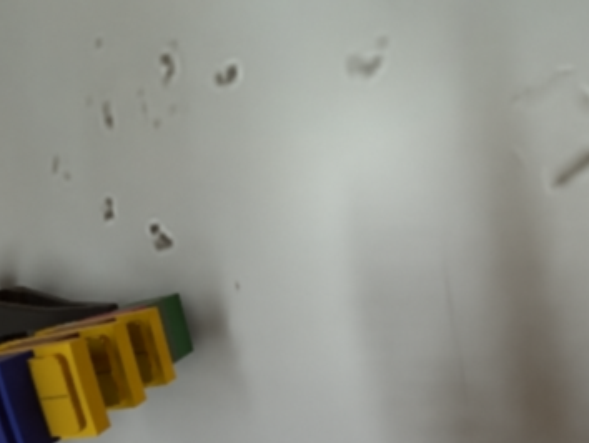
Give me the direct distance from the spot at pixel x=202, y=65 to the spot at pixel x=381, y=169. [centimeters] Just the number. 10.9
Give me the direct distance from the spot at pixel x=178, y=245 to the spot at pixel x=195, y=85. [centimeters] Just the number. 8.3
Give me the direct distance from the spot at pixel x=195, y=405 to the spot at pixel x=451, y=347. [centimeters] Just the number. 14.2
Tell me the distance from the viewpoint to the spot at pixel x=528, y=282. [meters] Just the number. 0.258
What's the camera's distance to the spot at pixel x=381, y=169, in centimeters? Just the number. 27.2
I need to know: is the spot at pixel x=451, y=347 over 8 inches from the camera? yes
